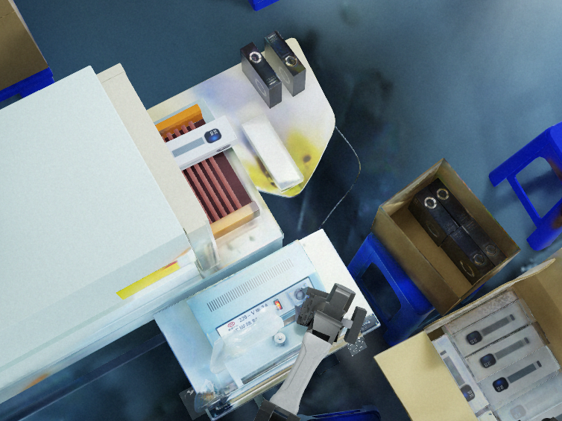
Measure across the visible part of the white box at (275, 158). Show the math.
Real size ≈ 23.8 cm
Edges: (251, 119), (293, 186)
Size in the image = √((293 − 251)² + (186 − 119)²) = 79 px
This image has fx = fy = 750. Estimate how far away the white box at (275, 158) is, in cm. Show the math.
Distance = focal length × real size / size in the image = 750 × 23.8 / 79 = 225.9 cm
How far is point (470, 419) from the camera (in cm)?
198.9
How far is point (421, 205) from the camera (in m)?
2.189
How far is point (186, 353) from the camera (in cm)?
201.2
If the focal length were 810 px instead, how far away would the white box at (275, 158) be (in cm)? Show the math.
Distance = focal length × real size / size in the image = 810 × 23.8 / 79 = 244.0 cm
